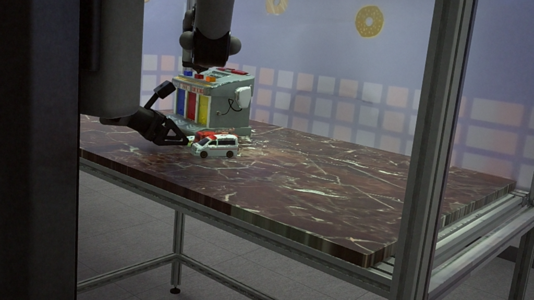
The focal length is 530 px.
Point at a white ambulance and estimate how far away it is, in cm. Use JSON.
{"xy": [229, 148], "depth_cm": 120.7}
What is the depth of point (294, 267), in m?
2.449
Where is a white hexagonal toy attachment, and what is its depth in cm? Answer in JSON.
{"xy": [242, 100], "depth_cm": 142.8}
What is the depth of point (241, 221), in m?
0.878
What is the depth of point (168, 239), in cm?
262.6
